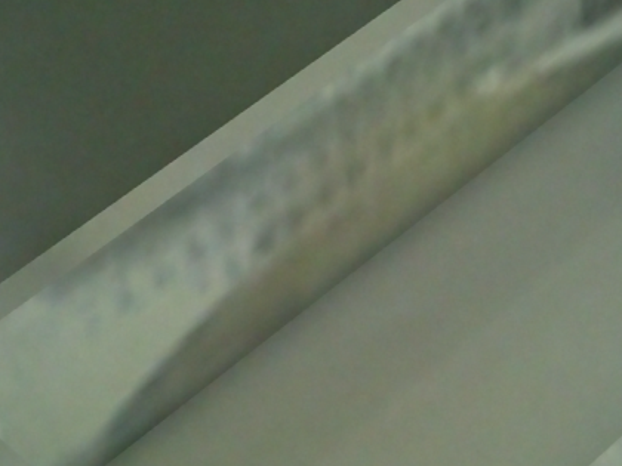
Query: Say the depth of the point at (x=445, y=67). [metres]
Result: roughly 0.347 metres
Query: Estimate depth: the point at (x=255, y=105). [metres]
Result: roughly 0.324 metres
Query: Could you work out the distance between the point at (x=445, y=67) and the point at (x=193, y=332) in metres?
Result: roughly 0.063 metres
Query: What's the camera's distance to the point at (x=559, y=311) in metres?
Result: roughly 0.344 metres
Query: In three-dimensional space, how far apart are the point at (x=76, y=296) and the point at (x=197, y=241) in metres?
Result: roughly 0.024 metres
